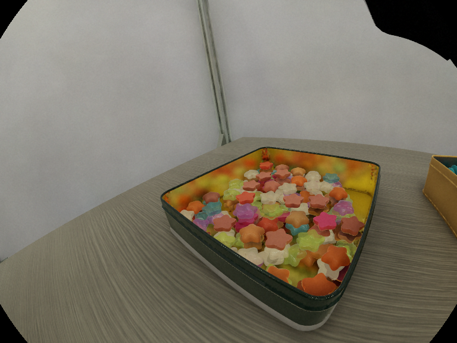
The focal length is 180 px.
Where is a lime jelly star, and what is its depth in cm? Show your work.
Pixel: (269, 209)
Edge pixels: (260, 211), (283, 211)
Size in the image = 283 − 260 = 23 px
Real size ≈ 2.0 cm
Distance = focal length × real size ÷ size in the image = 180 × 2.0 ÷ 23 = 15.7 cm
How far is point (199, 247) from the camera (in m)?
0.128
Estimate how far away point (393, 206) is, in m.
0.139
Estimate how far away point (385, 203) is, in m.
0.147
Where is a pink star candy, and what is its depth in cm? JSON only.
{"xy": [316, 202], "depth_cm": 15.0}
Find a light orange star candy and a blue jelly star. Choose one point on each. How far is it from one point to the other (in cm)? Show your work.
Light orange star candy: pixel (254, 236), depth ≈ 13.0 cm
Blue jelly star: pixel (209, 208), depth ≈ 17.3 cm
Gap across the image ≈ 4.0 cm
Depth gap = 17.3 − 13.0 = 4.3 cm
Total distance = √(gap across the image² + depth gap²) = √(4.0² + 4.3²) = 5.9 cm
